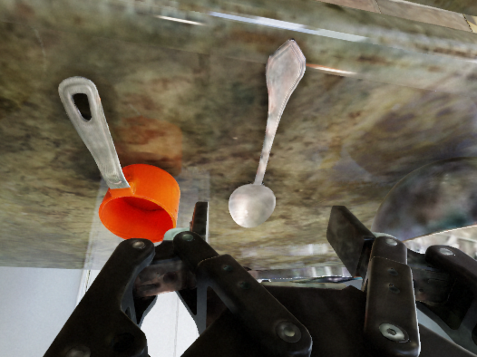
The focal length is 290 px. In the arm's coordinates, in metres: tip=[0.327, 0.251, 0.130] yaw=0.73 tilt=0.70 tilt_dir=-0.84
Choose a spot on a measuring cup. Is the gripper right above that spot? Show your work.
Measuring cup: pixel (154, 194)
Spot straight below the gripper: (262, 163)
Error right in the picture ≈ -0.069 m
Error up in the picture ≈ -0.014 m
Picture right, in the arm's axes = (cos(yaw), sin(yaw)) = (cos(0.73), sin(0.73)) = (0.745, 0.667)
Picture up, in the arm's axes = (-sin(yaw), cos(yaw)) = (-0.667, 0.745)
Move = error right · picture right + error up · picture up = -0.069 · (0.745, 0.667) + (-0.014) · (-0.667, 0.745) = (-0.042, -0.056) m
Target = tip + move = (0.327, 0.251) + (-0.042, -0.056) = (0.285, 0.195) m
Distance to move = √((-0.042)² + (-0.056)²) = 0.070 m
Lined up (within 0.02 m)? 0.070 ≥ 0.02, so no
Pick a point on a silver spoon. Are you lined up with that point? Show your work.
Silver spoon: pixel (249, 205)
Spot straight below the gripper: (262, 163)
Error right in the picture ≈ 0.002 m
Error up in the picture ≈ -0.076 m
Picture right, in the arm's axes = (cos(yaw), sin(yaw)) = (cos(0.73), sin(0.73)) = (0.745, 0.667)
Picture up, in the arm's axes = (-sin(yaw), cos(yaw)) = (-0.667, 0.745)
Move = error right · picture right + error up · picture up = 0.002 · (0.745, 0.667) + (-0.076) · (-0.667, 0.745) = (0.052, -0.055) m
Target = tip + move = (0.327, 0.251) + (0.052, -0.055) = (0.379, 0.196) m
Distance to move = √(0.052² + (-0.055)²) = 0.076 m
Lined up (within 0.02 m)? 0.076 ≥ 0.02, so no
